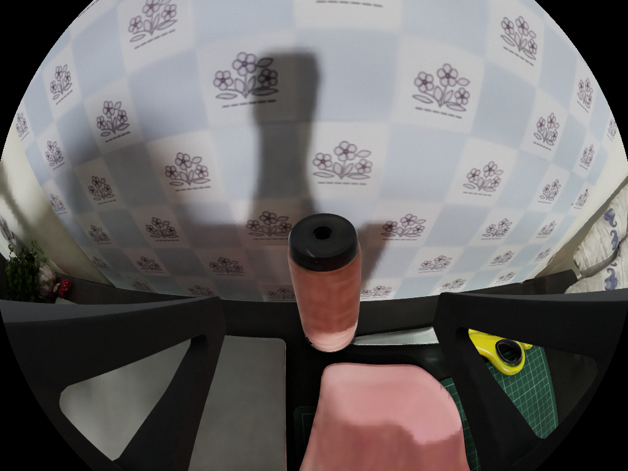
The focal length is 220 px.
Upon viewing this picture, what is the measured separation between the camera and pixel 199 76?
7.2cm

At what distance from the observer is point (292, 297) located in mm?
203

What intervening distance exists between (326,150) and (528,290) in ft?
1.078

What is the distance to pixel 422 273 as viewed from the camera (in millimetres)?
175

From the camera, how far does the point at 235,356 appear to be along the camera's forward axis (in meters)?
0.155

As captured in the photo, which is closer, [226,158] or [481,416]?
[481,416]

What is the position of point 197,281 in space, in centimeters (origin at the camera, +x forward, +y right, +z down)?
(18.7, -11.0, 4.4)

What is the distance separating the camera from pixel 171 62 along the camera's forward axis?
0.064 metres

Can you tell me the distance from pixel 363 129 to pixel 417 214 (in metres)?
0.064

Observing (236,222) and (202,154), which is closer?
(202,154)

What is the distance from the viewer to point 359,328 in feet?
0.627

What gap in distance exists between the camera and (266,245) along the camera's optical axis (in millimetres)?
151

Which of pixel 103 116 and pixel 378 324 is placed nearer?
pixel 103 116

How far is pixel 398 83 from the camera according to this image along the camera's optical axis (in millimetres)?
73

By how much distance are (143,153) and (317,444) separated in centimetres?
22.3

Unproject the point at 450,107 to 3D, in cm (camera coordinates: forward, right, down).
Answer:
(7.6, 6.2, -5.8)

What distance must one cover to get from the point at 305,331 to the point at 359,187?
11.3 cm

